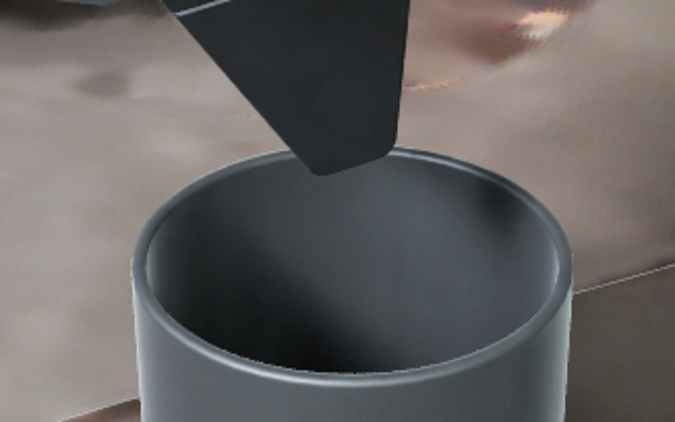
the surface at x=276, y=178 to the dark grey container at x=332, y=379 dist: 5cm
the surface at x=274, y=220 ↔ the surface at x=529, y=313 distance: 4cm
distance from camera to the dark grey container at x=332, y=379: 23cm
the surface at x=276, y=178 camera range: 27cm
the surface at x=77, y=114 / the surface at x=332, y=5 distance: 17cm
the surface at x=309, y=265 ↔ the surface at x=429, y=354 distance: 2cm
